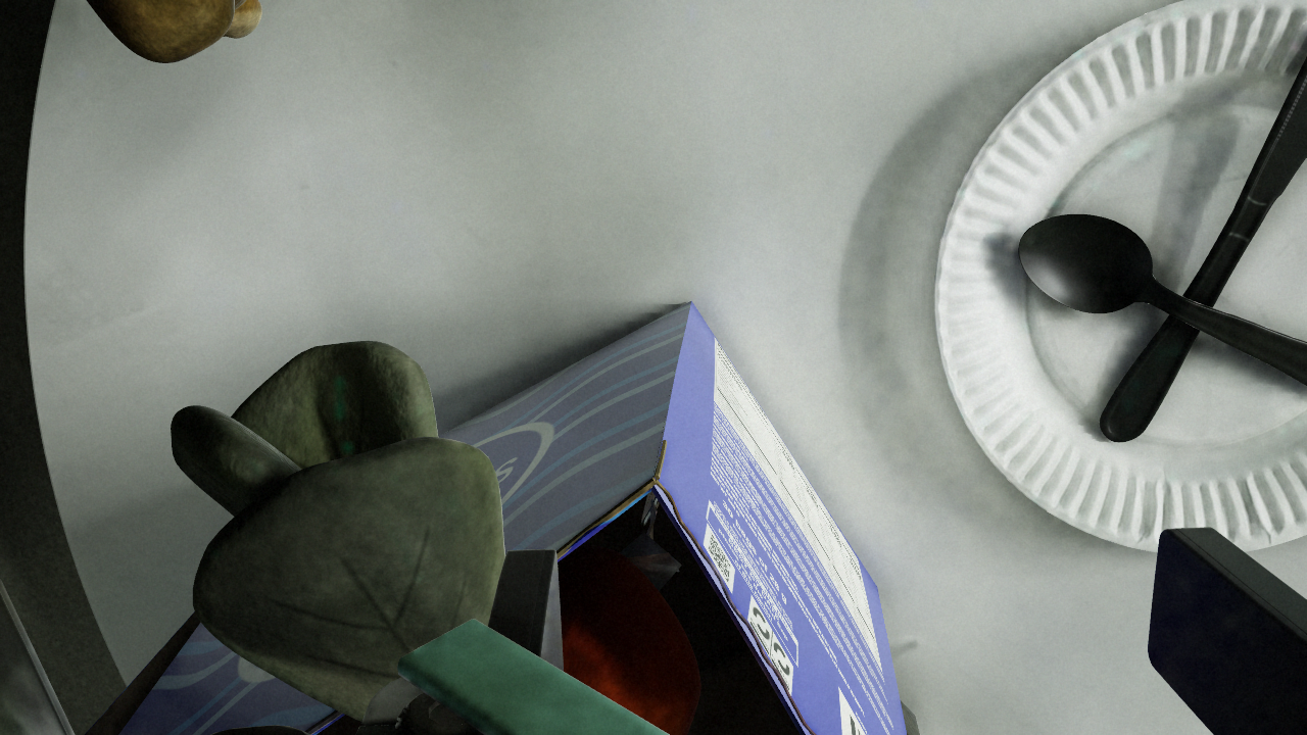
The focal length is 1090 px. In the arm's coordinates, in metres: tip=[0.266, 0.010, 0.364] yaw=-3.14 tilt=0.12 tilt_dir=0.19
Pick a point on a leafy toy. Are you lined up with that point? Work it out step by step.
Leafy toy: pixel (393, 512)
Where the gripper would land: (785, 234)
Gap right in the picture ≈ -0.079 m
Gap up in the picture ≈ -0.004 m
Picture right, in the arm's axes = (cos(yaw), sin(yaw)) = (cos(-3.14), sin(-3.14)) = (-1.000, -0.002)
Picture up, in the arm's axes = (-sin(yaw), cos(yaw)) = (0.002, -1.000)
Move = gap right · picture right + gap up · picture up = -0.079 · (-1.000, -0.002) + (-0.004) · (0.002, -1.000) = (0.079, 0.004) m
Goal = tip + move = (0.266, 0.010) + (0.079, 0.004) = (0.345, 0.014) m
Distance to move = √(0.079² + 0.004²) = 0.079 m
Lined up (within 0.02 m)? 0.079 ≥ 0.02, so no
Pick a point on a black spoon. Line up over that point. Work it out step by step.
Black spoon: pixel (1077, 258)
Where the gripper would land: (785, 234)
Gap right in the picture ≈ 0.116 m
Gap up in the picture ≈ -0.009 m
Picture right, in the arm's axes = (cos(yaw), sin(yaw)) = (cos(-3.14), sin(-3.14)) = (-1.000, -0.002)
Picture up, in the arm's axes = (-sin(yaw), cos(yaw)) = (0.002, -1.000)
Move = gap right · picture right + gap up · picture up = 0.116 · (-1.000, -0.002) + (-0.009) · (0.002, -1.000) = (-0.116, 0.009) m
Goal = tip + move = (0.266, 0.010) + (-0.116, 0.009) = (0.150, 0.019) m
Distance to move = √((-0.116)² + 0.009²) = 0.116 m
Lined up to begin with (within 0.02 m)? 0.116 ≥ 0.02, so no
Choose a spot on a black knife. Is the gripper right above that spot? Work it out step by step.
Black knife: pixel (1265, 177)
Where the gripper would land: (785, 234)
Gap right in the picture ≈ 0.180 m
Gap up in the picture ≈ 0.024 m
Picture right, in the arm's axes = (cos(yaw), sin(yaw)) = (cos(-3.14), sin(-3.14)) = (-1.000, -0.002)
Picture up, in the arm's axes = (-sin(yaw), cos(yaw)) = (0.002, -1.000)
Move = gap right · picture right + gap up · picture up = 0.180 · (-1.000, -0.002) + 0.024 · (0.002, -1.000) = (-0.180, -0.024) m
Goal = tip + move = (0.266, 0.010) + (-0.180, -0.024) = (0.086, -0.014) m
Distance to move = √((-0.180)² + (-0.024)²) = 0.182 m
Lined up (within 0.02 m)? 0.182 ≥ 0.02, so no
